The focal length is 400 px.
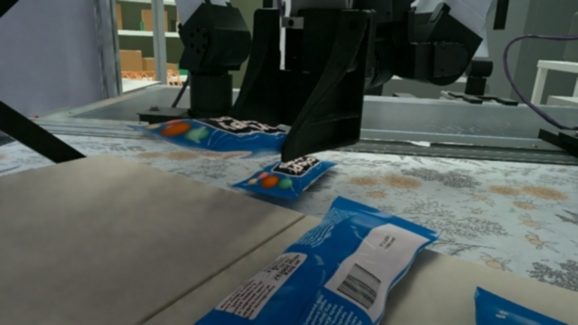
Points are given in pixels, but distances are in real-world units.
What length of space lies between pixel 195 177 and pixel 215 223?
6.75 inches

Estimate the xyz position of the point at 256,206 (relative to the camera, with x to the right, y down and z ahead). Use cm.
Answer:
(-2.3, 3.2, 28.4)

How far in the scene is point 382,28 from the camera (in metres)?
0.42

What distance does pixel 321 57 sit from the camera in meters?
0.33

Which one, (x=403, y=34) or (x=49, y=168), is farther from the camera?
(x=403, y=34)

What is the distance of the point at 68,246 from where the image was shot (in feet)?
0.72

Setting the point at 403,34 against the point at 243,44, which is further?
the point at 243,44

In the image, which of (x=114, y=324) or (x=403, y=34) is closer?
(x=114, y=324)

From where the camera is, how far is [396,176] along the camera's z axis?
45.0cm

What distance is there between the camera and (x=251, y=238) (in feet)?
0.78

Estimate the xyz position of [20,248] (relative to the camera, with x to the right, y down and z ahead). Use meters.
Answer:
(-0.145, 0.047, 0.214)

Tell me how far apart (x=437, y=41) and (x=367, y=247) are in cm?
28.2

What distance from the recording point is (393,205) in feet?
1.21

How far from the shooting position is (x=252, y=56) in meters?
0.34

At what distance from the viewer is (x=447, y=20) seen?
390 millimetres

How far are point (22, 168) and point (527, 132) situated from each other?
0.76m

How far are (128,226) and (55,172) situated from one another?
0.437 feet
